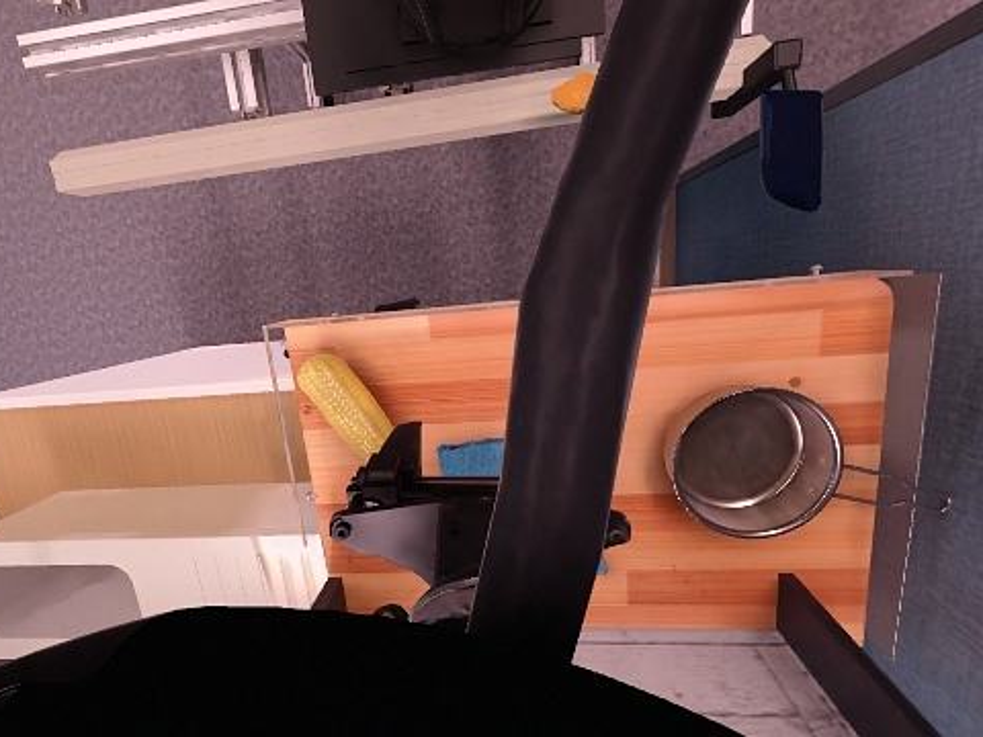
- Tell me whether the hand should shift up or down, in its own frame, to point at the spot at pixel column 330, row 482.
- Down.
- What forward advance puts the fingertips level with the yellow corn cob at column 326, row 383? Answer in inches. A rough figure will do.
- Approx. 3 in.
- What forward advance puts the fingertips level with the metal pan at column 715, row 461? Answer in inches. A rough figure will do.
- Approx. 3 in.
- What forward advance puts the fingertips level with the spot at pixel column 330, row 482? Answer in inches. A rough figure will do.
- Approx. 4 in.
